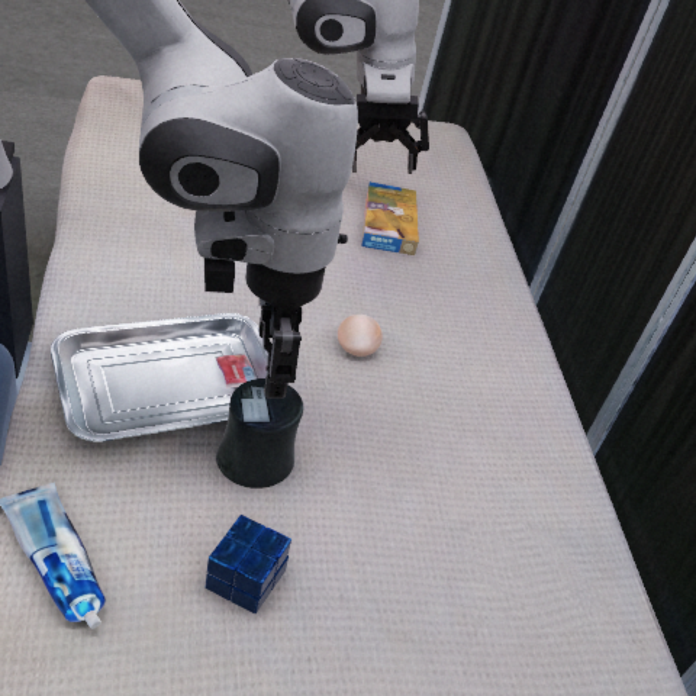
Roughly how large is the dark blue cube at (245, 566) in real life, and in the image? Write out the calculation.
Real span ≈ 8.1 cm
Edges: (228, 600), (265, 527)
Apparent span = √((265 - 228)² + (600 - 527)²) = 82 px
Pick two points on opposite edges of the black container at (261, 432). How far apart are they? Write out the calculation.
Real span ≈ 7.7 cm
Edges: (226, 425), (294, 442)
Apparent span = √((294 - 226)² + (442 - 425)²) = 70 px
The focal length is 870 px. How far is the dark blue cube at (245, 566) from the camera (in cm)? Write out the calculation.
Distance = focal length · real span / apparent span = 870 · 8.1 / 82 = 85.9 cm
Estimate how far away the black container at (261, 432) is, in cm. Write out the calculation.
Distance = focal length · real span / apparent span = 870 · 7.7 / 70 = 95.7 cm
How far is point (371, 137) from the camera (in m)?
1.377
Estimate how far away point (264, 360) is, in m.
1.121
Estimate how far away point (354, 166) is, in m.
1.409
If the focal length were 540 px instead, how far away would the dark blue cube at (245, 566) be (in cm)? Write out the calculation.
Distance = focal length · real span / apparent span = 540 · 8.1 / 82 = 53.3 cm
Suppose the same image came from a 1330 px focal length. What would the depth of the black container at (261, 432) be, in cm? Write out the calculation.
Distance = focal length · real span / apparent span = 1330 · 7.7 / 70 = 146.3 cm
